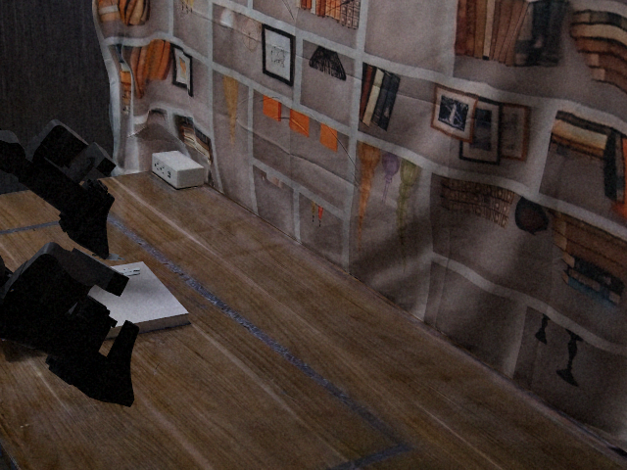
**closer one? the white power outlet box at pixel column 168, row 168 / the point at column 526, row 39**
The point at column 526, row 39

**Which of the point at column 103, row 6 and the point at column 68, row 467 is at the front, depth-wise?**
The point at column 68, row 467

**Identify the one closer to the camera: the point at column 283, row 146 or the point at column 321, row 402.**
The point at column 321, row 402

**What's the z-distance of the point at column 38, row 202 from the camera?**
2.40 meters

